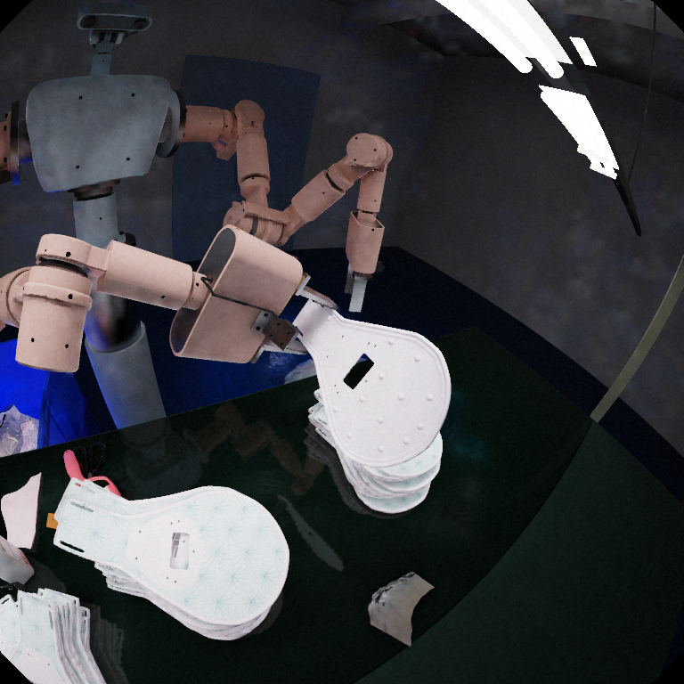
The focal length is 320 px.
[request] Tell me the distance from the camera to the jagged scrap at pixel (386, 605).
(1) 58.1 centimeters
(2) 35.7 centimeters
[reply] 2
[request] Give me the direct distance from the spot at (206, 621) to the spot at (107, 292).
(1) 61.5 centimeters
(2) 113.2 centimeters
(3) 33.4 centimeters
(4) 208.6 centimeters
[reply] 3
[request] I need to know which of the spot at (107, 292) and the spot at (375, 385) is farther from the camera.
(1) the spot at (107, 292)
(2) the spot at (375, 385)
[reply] 2
